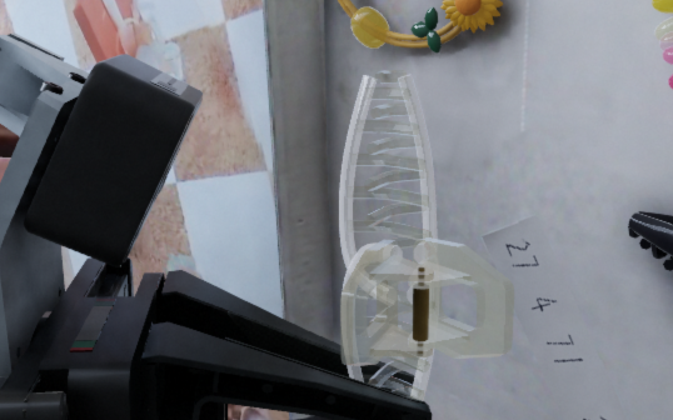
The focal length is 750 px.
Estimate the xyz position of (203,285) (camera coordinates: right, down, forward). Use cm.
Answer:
(-4.0, 2.3, 22.8)

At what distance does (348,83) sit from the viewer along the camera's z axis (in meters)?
0.276

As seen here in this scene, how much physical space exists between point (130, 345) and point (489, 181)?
126 millimetres

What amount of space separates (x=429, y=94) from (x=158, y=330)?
4.76 inches

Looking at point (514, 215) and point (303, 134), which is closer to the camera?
point (514, 215)

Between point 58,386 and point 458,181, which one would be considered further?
point 458,181

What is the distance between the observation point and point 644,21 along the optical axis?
202mm

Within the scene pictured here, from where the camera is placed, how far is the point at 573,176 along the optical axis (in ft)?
0.743

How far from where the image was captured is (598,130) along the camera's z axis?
8.57 inches

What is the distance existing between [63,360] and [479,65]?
0.149 meters

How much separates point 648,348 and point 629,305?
0.045ft

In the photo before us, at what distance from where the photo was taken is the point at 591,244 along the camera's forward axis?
0.228m

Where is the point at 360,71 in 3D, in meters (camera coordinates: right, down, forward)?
(0.009, -0.050, 0.271)

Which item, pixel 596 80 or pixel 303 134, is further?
pixel 303 134

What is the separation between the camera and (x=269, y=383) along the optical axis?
192mm

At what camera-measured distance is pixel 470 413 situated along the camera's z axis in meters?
0.275

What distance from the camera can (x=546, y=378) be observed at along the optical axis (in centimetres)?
25.0
